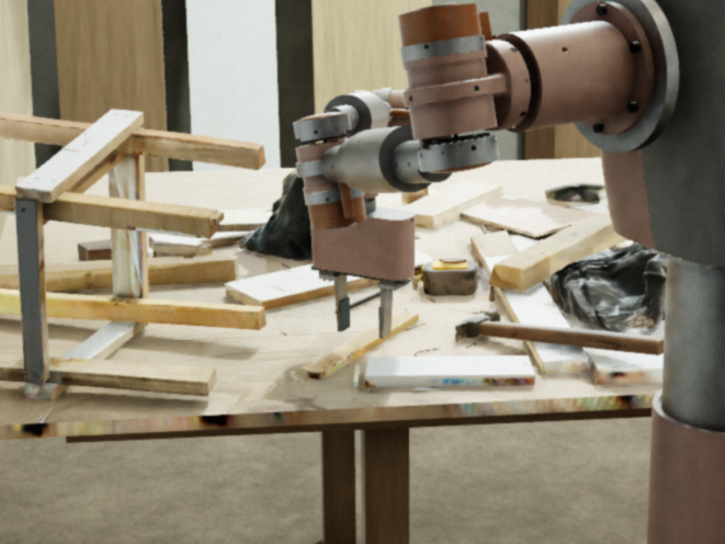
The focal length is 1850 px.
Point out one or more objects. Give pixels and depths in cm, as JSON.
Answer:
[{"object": "wooden slat", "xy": [347, 357], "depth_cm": 240.8}, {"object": "plywood offcut", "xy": [509, 206], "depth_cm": 308.4}, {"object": "yellow tape measure", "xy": [461, 279], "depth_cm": 267.1}]

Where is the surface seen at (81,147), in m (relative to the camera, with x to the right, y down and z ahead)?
(-0.352, -0.156, 2.332)

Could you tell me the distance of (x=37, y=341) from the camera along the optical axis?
226.9cm

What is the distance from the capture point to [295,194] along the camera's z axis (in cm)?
283.3

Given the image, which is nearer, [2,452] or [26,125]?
[26,125]

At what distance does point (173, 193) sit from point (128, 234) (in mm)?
741

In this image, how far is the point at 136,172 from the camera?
2470 millimetres

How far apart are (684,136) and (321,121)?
0.424 meters

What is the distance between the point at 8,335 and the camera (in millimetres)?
2540

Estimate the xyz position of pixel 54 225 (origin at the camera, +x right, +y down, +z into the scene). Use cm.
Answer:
(-50.7, -7.7, 305.9)

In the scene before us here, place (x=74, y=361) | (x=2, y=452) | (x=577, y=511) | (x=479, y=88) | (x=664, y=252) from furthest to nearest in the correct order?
(x=2, y=452)
(x=577, y=511)
(x=74, y=361)
(x=664, y=252)
(x=479, y=88)

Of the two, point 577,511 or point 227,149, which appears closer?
point 227,149

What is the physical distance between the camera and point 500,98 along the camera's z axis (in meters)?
1.711

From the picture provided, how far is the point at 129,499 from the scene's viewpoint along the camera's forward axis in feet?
12.280

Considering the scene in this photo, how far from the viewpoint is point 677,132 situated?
1806 millimetres

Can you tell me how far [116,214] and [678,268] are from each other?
0.677 metres

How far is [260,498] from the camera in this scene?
12.278ft

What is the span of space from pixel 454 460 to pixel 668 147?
7.099 ft
